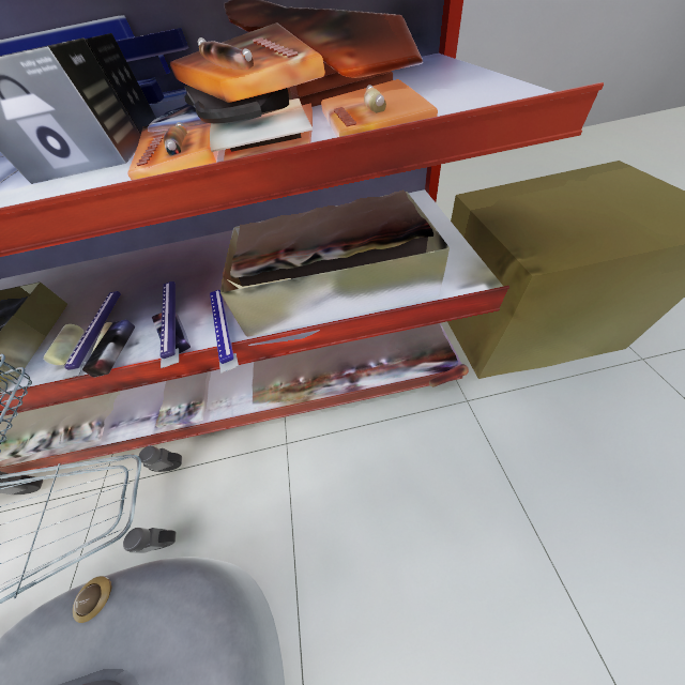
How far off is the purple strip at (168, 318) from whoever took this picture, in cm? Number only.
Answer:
64.0
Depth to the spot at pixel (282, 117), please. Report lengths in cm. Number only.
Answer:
39.7
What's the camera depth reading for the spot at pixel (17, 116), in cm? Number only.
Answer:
38.8
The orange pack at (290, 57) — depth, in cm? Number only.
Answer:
36.3
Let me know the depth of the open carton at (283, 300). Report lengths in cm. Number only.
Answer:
56.6
